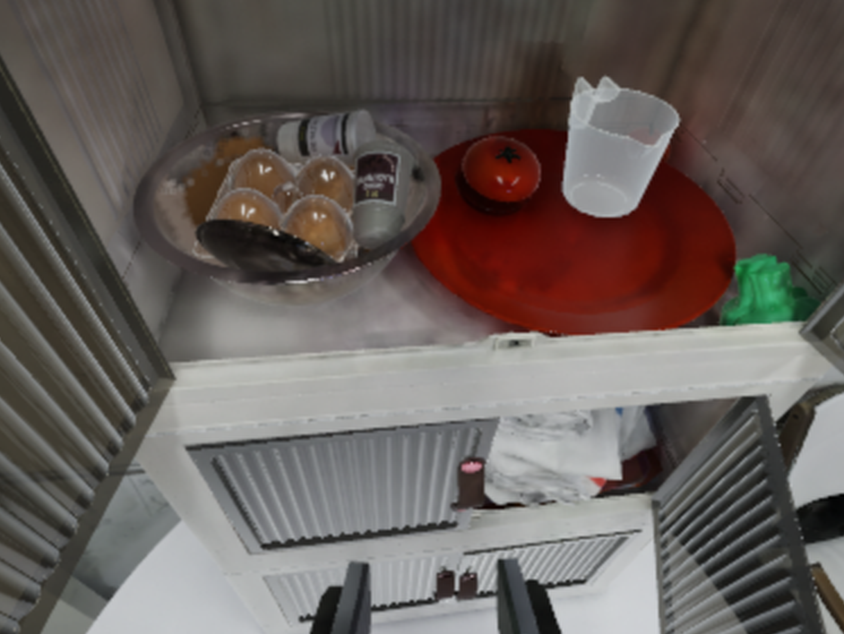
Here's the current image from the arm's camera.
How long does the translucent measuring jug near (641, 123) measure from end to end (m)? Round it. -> 0.11
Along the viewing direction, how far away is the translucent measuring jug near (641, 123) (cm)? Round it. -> 43
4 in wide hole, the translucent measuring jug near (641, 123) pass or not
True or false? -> True
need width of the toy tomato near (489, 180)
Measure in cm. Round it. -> 7
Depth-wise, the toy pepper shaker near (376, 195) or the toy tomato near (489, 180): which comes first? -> toy pepper shaker
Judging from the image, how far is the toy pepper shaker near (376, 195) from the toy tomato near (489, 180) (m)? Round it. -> 0.12
